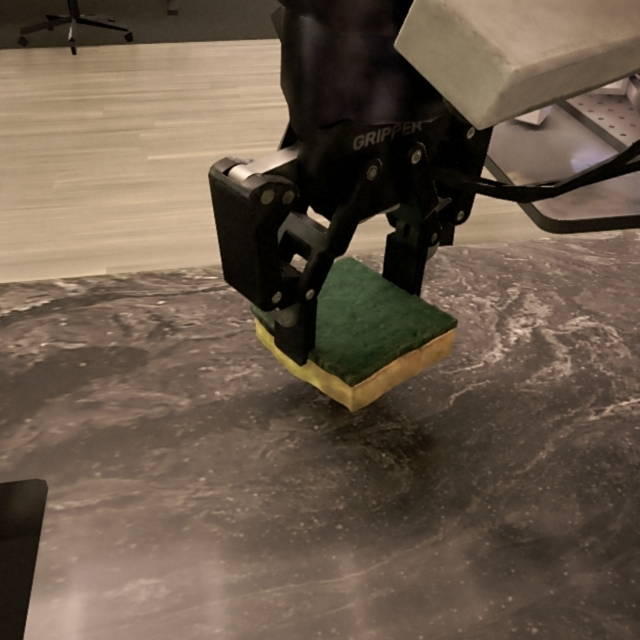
[INFO] camera proximity the point at (209, 520) vs the point at (291, 40): The point at (291, 40).
[INFO] camera proximity the point at (586, 345) vs the point at (594, 540): The point at (594, 540).
[INFO] the point at (187, 538) distance to camera: 31.0 cm.
[INFO] Distance (the point at (291, 40), the point at (209, 520)): 20.1 cm.
[INFO] Distance (the point at (594, 540), the point at (273, 225)): 19.1 cm.
[INFO] distance from camera to the point at (273, 225): 27.3 cm.
[INFO] Euclidean the point at (377, 638)–the point at (586, 345): 22.7 cm.
[INFO] the point at (377, 638) depth value: 27.4 cm.
